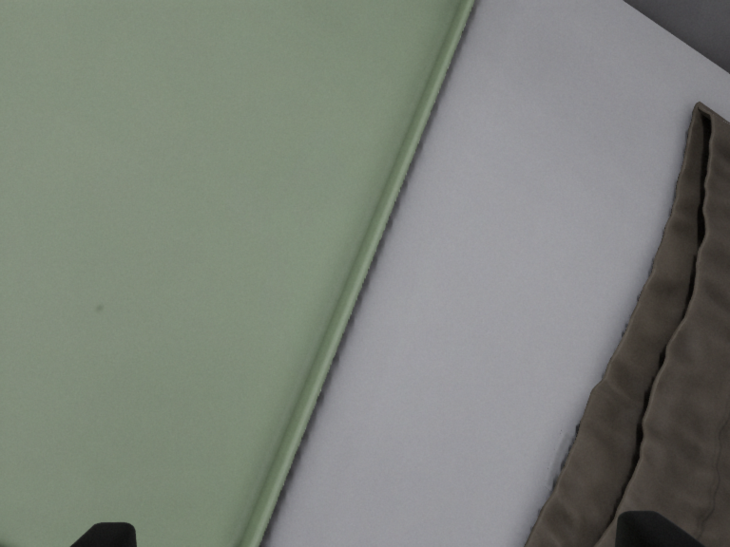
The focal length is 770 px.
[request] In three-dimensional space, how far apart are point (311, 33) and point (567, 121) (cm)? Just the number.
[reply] 14.4
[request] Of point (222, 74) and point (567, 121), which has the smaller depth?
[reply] point (222, 74)
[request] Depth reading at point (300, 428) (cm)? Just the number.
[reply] 27.8
